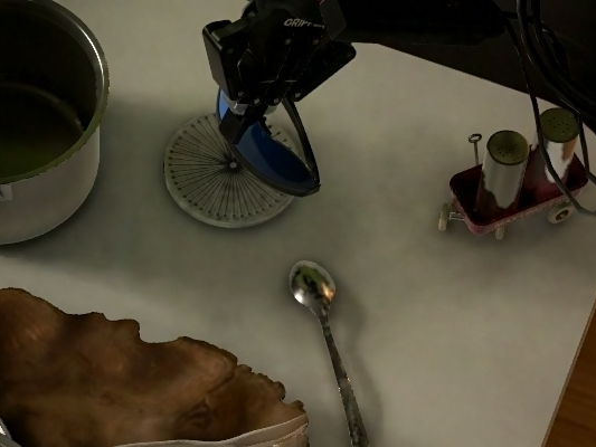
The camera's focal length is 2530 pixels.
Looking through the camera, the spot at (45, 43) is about 1.91 m away.
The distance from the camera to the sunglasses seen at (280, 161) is 1.82 m.
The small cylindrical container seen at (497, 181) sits 1.84 m from the camera.
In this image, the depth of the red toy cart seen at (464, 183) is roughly 1.90 m.
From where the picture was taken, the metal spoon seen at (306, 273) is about 1.87 m away.
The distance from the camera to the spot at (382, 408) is 1.83 m.
